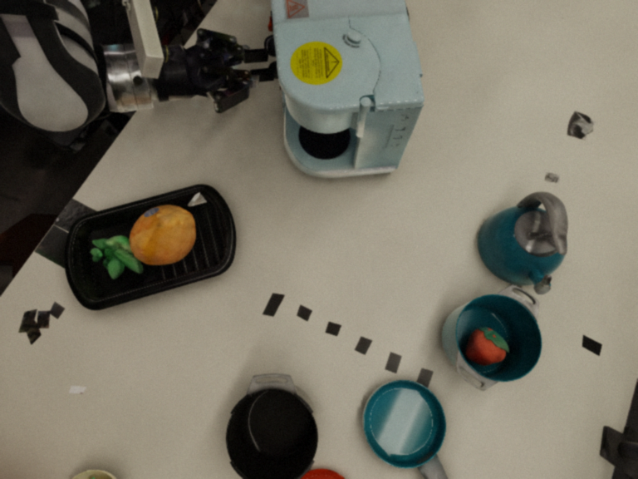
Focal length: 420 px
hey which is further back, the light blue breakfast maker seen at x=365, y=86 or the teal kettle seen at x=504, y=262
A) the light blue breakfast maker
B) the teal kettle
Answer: B
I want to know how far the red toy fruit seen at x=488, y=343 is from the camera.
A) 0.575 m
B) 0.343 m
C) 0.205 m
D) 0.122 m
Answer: A
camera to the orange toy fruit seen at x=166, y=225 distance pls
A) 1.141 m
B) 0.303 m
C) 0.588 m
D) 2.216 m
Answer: C
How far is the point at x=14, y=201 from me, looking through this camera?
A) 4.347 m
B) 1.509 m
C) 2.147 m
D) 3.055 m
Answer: B
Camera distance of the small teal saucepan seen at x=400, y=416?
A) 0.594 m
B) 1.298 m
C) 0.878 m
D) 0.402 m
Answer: A
